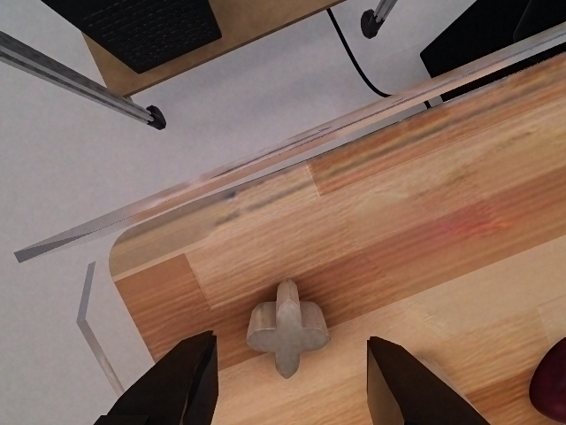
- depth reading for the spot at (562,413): 125 mm
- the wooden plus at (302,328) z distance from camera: 106 mm
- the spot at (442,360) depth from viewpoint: 134 mm
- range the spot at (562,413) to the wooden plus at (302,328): 132 mm
